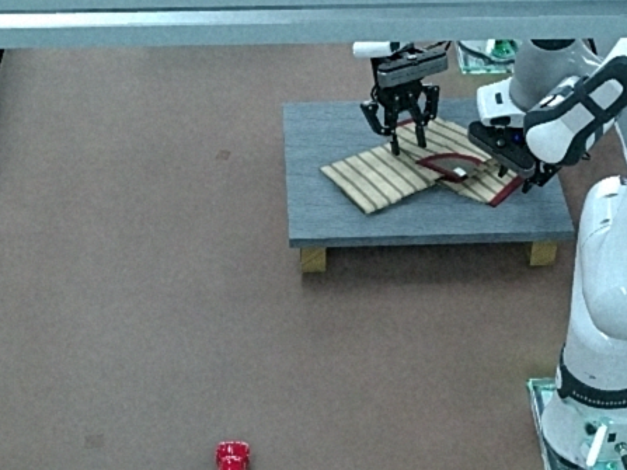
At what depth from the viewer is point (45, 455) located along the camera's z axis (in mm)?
1990

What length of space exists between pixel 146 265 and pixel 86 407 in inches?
12.54

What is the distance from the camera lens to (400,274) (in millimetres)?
2281

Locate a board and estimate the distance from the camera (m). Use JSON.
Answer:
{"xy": [321, 135], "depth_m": 2.418}

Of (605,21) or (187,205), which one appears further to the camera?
(187,205)

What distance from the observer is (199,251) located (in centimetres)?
232.2

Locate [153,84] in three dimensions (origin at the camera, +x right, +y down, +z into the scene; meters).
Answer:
(-0.315, -0.296, 2.695)

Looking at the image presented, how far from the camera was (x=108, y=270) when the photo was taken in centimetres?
228.7

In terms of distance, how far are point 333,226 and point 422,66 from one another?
29.6 centimetres

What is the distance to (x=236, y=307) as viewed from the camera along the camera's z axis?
2.220 metres

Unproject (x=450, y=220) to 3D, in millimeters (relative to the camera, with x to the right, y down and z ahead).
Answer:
(223, -23, 2243)

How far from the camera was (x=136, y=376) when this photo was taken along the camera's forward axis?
6.909ft

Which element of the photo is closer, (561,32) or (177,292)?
(561,32)

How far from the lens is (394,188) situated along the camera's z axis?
228.0 centimetres

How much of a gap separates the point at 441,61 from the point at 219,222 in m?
0.479

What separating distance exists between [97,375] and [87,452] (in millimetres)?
150

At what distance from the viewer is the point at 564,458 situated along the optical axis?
1969mm

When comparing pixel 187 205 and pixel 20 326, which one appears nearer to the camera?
pixel 20 326
